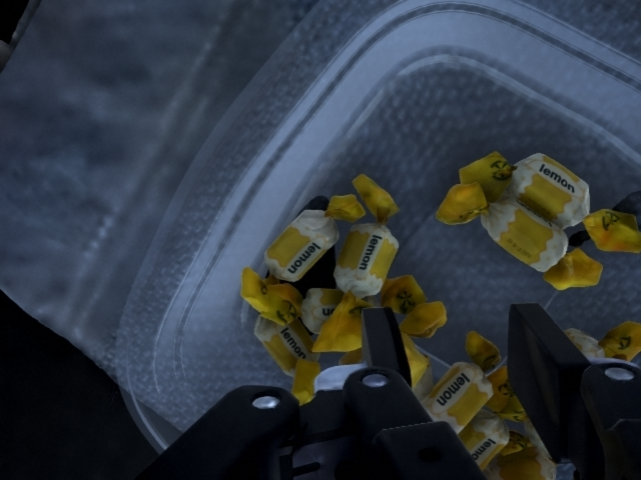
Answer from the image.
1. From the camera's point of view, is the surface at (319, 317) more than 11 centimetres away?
Yes
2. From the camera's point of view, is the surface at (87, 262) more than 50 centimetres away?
No
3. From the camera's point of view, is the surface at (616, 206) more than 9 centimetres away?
Yes
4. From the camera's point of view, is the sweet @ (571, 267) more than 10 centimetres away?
Yes
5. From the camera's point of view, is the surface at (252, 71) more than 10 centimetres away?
Yes
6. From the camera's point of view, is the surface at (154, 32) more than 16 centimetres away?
Yes
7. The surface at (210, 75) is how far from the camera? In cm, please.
About 23.1 centimetres.
